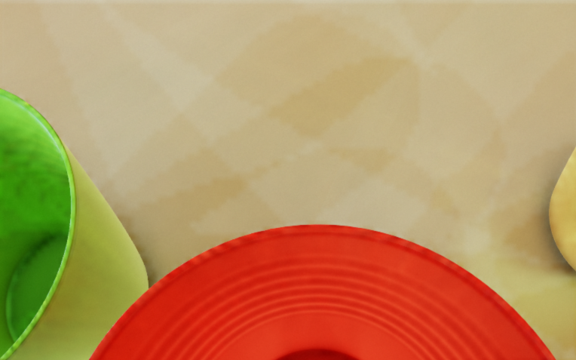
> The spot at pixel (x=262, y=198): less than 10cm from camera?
nope
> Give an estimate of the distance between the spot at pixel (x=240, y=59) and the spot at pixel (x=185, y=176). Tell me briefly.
About 5.6cm.
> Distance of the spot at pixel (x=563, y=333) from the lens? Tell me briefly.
The spot at pixel (x=563, y=333) sits about 18.0cm away.
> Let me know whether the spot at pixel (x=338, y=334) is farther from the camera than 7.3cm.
yep
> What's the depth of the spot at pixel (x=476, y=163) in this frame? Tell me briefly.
Depth: 20.4cm.
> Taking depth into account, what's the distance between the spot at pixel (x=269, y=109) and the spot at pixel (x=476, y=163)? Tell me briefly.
Around 8.3cm.
